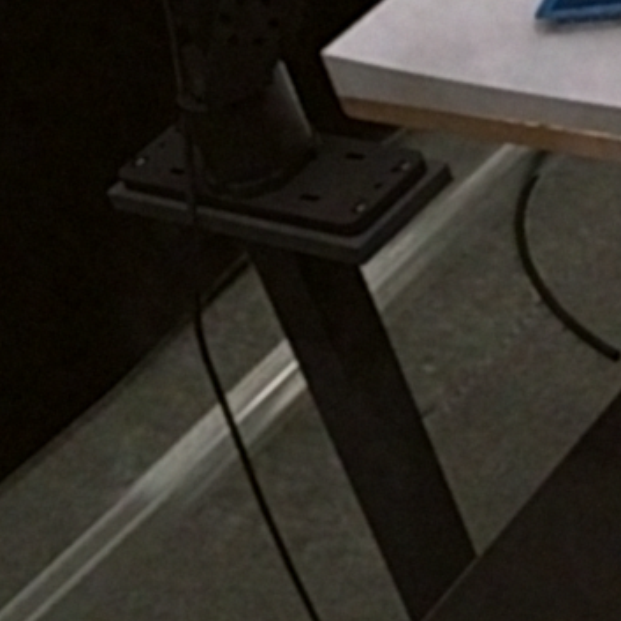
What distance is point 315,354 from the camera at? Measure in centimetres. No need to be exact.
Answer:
about 112 centimeters
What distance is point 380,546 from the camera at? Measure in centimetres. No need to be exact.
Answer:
about 123 centimeters
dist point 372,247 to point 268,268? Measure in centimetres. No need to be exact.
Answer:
about 12 centimeters
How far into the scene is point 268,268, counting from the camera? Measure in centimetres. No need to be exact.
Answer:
about 109 centimeters
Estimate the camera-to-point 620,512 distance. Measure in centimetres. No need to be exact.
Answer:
about 103 centimeters
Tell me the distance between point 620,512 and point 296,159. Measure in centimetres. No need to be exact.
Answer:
about 27 centimeters
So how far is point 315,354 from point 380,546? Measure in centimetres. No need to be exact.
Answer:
about 17 centimeters
